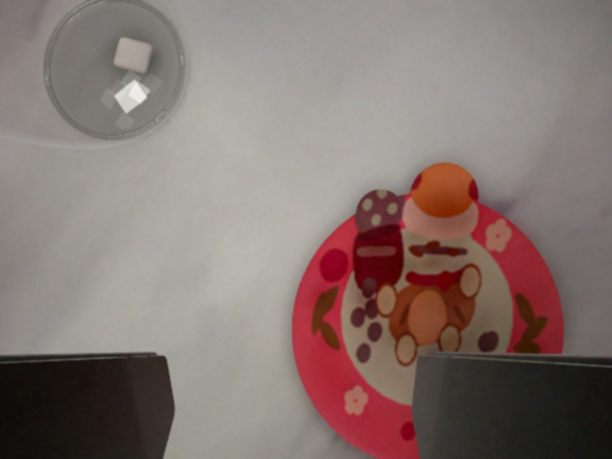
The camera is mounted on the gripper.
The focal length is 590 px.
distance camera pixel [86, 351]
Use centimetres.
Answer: 26.2 cm
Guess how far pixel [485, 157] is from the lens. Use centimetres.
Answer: 24.3 cm
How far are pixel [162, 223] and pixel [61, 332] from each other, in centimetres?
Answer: 6.7 cm
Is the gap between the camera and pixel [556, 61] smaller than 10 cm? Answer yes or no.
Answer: no
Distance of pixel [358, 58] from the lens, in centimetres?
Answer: 24.9 cm
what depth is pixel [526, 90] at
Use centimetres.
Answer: 24.1 cm
